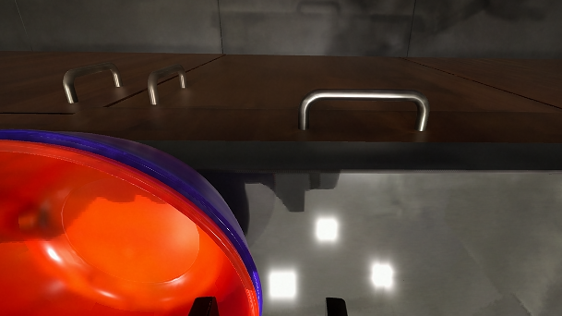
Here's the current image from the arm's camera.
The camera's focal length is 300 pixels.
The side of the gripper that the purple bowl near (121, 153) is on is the left.
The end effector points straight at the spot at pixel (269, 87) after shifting 0.039 m left and 0.018 m up.
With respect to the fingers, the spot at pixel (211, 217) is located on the left.
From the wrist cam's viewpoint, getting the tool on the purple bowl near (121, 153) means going up.
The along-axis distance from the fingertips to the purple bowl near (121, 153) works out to 0.005 m.
